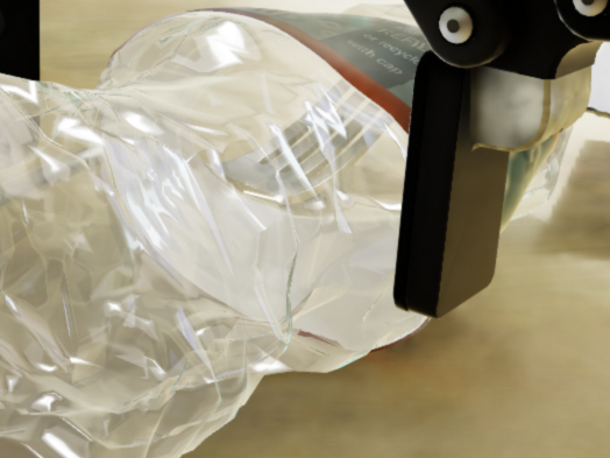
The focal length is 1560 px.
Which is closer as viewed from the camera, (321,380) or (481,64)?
(481,64)

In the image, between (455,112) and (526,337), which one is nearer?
(455,112)

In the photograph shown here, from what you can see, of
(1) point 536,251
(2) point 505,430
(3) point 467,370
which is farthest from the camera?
(1) point 536,251

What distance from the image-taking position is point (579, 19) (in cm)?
19.9

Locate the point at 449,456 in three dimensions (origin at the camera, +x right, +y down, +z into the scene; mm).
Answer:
(22, 34, 235)

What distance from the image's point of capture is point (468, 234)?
8.98 inches

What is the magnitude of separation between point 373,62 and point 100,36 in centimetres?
22.7

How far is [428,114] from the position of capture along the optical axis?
0.22 m

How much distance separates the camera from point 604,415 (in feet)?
0.82

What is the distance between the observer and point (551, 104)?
8.27 inches

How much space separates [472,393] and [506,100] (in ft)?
0.20

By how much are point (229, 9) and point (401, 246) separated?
0.07 meters

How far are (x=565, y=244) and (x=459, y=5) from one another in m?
0.13

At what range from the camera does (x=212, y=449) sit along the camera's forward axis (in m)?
0.23

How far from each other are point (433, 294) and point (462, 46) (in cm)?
3.7

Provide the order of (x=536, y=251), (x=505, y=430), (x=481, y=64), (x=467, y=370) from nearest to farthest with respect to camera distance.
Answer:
(x=481, y=64)
(x=505, y=430)
(x=467, y=370)
(x=536, y=251)

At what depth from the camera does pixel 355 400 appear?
0.25 m

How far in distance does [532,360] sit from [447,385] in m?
0.02

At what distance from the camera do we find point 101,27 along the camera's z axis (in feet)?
1.60

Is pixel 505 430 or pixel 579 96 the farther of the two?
pixel 505 430

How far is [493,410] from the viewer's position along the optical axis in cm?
25.0

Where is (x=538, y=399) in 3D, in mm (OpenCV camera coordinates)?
(38, 28, 255)

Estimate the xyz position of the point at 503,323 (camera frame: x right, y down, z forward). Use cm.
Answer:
(3.6, 1.7, 28.4)
